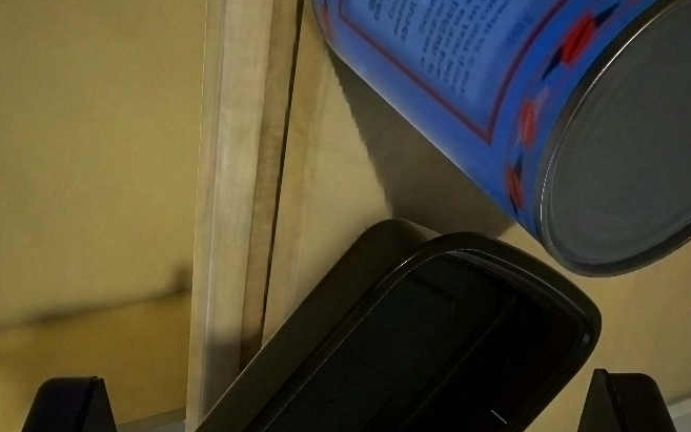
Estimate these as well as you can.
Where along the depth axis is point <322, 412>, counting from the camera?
14.1 inches.
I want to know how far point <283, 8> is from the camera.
11.1 inches.
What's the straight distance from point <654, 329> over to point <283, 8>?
12.5 inches.
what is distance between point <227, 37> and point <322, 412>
6.9 inches.
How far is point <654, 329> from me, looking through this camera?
18.7 inches.
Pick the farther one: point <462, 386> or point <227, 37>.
Point <462, 386>.
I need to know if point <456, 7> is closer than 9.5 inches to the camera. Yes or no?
Yes.
